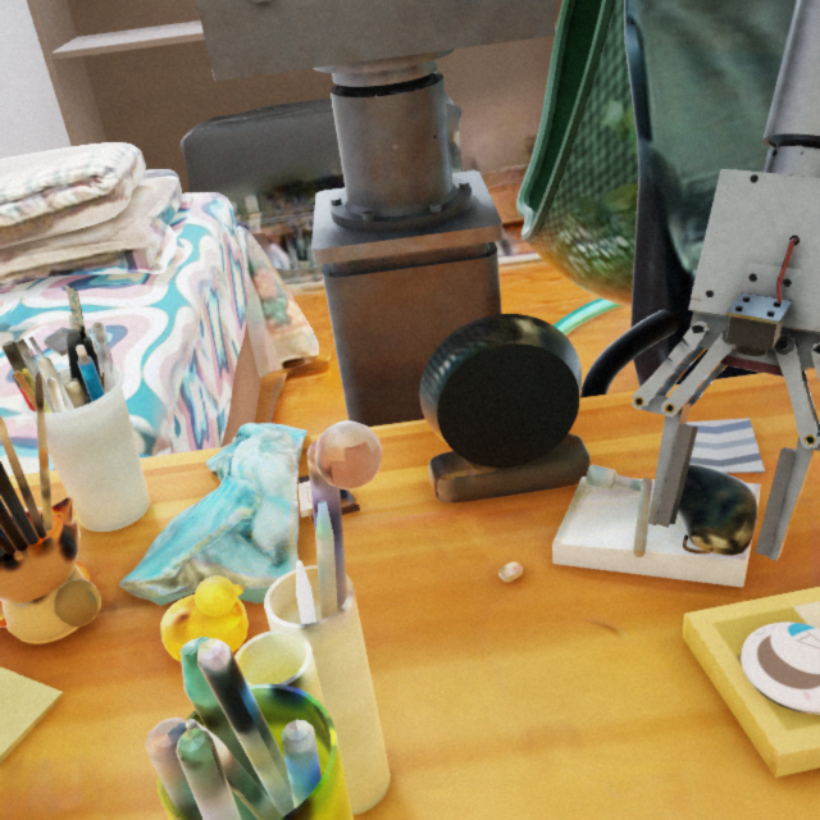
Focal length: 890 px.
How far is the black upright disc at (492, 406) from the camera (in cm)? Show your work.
Actual span ≈ 10.5 cm
Endpoints: (424, 415), (580, 396)
Apparent span = sqrt((580 - 424)^2 + (415 - 396)^2) = 157 px
Distance from the camera = focal length * actual span / apparent span = 890 * 10.5 / 157 = 59.5 cm
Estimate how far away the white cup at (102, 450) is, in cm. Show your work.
Actual span ≈ 5.7 cm
Endpoints: (52, 461), (135, 444)
Apparent span = sqrt((135 - 52)^2 + (461 - 444)^2) = 85 px
Distance from the camera = focal length * actual span / apparent span = 890 * 5.7 / 85 = 59.7 cm
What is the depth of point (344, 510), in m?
0.638
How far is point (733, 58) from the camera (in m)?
0.904
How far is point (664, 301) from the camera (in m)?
0.969
